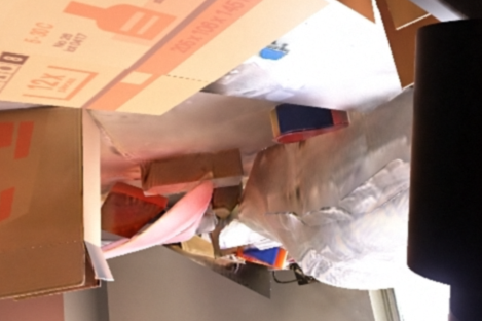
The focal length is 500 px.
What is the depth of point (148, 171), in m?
1.237
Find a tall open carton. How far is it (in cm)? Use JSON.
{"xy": [37, 234], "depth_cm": 76.3}
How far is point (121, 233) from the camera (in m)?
1.265
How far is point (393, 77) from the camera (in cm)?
88.2
